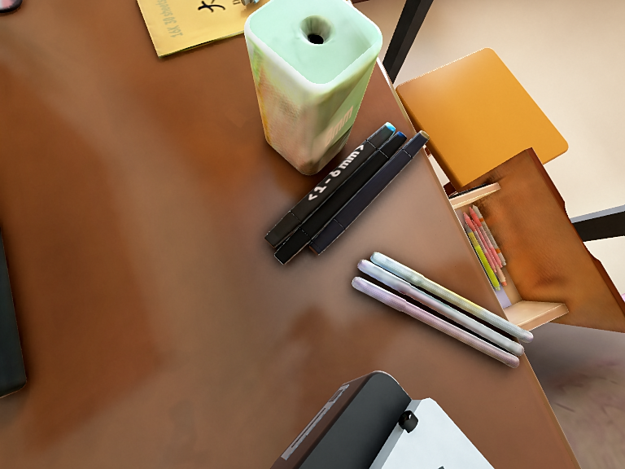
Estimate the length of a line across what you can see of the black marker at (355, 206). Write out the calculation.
Actual size ≈ 10.8 cm
Edge pixels: (313, 250), (397, 164)
Size in the image = √((397 - 313)² + (250 - 164)²) = 120 px
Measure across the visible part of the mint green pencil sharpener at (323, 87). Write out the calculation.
Actual size ≈ 7.4 cm
Edge pixels: (255, 87), (367, 87)
Size in the image = 367 - 255 = 112 px
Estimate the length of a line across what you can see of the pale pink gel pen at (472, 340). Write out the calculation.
Actual size ≈ 9.9 cm
Edge pixels: (405, 307), (519, 364)
Size in the image = √((519 - 405)² + (364 - 307)²) = 127 px
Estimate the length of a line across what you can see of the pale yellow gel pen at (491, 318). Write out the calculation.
Actual size ≈ 9.9 cm
Edge pixels: (422, 282), (532, 340)
Size in the image = √((532 - 422)² + (340 - 282)²) = 124 px
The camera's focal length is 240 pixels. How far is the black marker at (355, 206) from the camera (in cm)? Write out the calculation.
Distance = focal length · actual size / size in the image = 240 · 10.8 / 120 = 21.6 cm
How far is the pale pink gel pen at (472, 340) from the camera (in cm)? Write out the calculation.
Distance = focal length · actual size / size in the image = 240 · 9.9 / 127 = 18.7 cm
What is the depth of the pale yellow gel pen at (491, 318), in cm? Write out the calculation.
Distance = focal length · actual size / size in the image = 240 · 9.9 / 124 = 19.2 cm
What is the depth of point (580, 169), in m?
1.140
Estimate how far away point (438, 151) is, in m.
0.612
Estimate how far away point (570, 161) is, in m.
1.146
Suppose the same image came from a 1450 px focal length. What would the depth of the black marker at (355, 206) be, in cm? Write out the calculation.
Distance = focal length · actual size / size in the image = 1450 · 10.8 / 120 = 130.5 cm
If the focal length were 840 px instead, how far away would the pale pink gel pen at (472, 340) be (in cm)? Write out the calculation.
Distance = focal length · actual size / size in the image = 840 · 9.9 / 127 = 65.5 cm
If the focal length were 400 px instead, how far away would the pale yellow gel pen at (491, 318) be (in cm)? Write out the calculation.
Distance = focal length · actual size / size in the image = 400 · 9.9 / 124 = 31.9 cm
